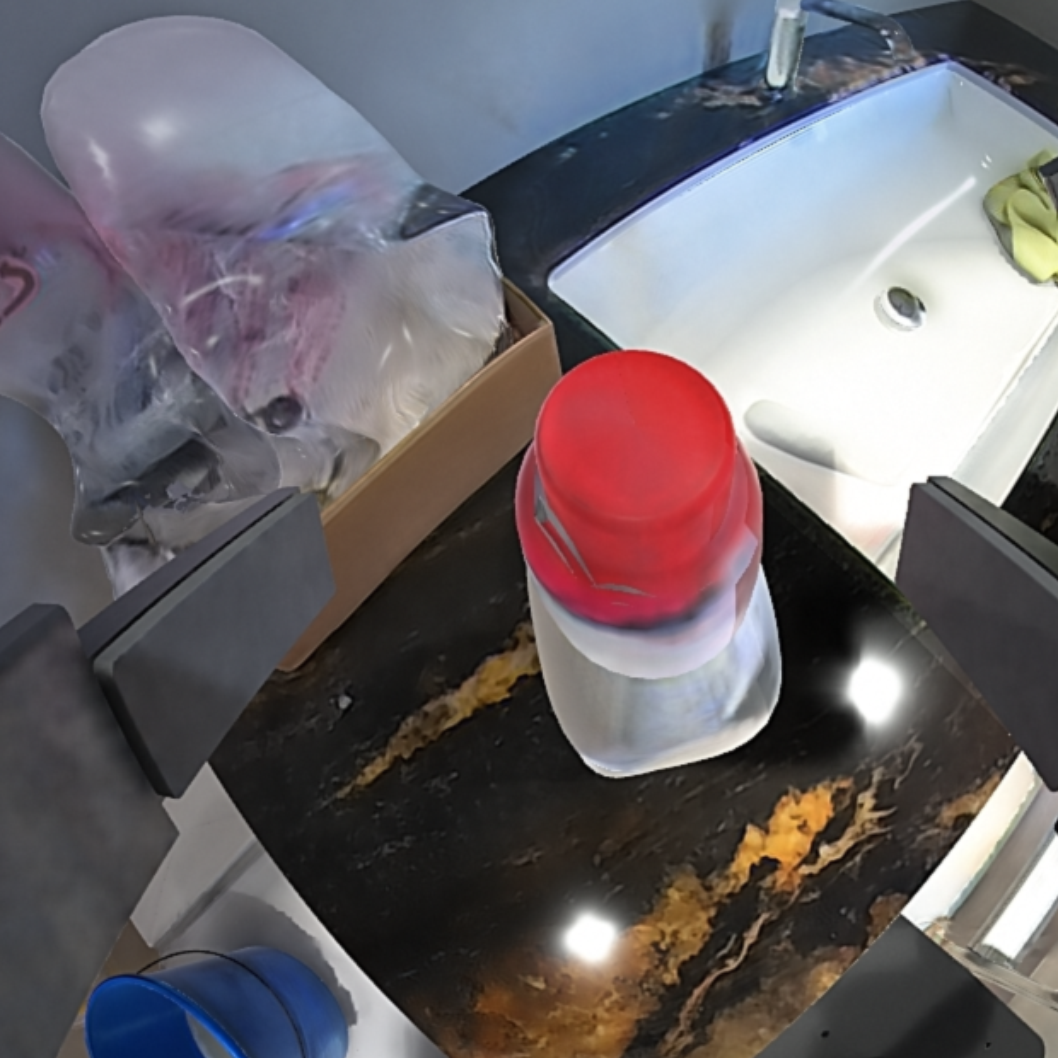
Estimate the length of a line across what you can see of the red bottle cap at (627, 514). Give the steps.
Actual size ≈ 3.3 cm
Edge pixels: (515, 514), (762, 514)
Size in pixels = 762 - 515 = 247 px
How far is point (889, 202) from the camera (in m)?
0.585
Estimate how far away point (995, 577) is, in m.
0.062
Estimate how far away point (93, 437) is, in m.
0.234
